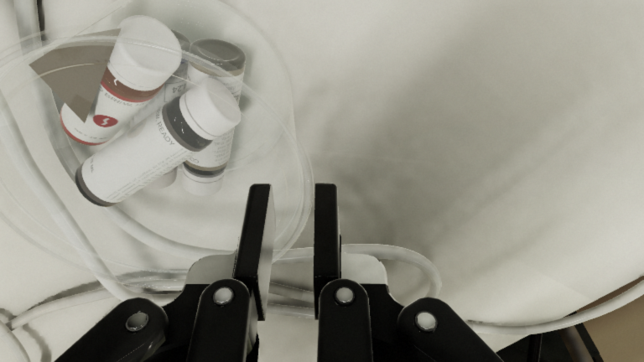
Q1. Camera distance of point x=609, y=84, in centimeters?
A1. It's 20.9 cm away.

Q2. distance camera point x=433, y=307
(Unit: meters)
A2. About 0.093 m from the camera.

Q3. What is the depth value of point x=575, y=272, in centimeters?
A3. Looks like 31.6 cm.

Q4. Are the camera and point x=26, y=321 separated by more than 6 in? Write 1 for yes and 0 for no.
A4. 1

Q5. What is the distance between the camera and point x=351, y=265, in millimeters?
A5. About 108 mm.

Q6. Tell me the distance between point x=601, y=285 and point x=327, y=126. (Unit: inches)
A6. It's about 10.7 in.

